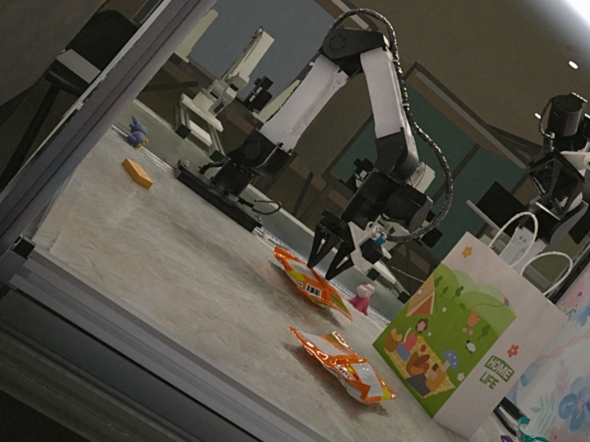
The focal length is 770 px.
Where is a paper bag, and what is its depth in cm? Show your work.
Position in the image: (492, 319)
Edges: (431, 274), (533, 360)
Size in the image = sqrt((533 - 431)^2 + (360 - 274)^2) = 133 px
True size: about 23.1 cm
Distance = focal length * true size / size in the image = 770 * 23.1 / 133 = 133.7 cm
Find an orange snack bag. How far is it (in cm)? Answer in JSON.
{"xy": [330, 357], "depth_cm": 101.3}
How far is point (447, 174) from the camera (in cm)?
137.2
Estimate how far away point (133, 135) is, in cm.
143.6
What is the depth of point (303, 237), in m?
1.934
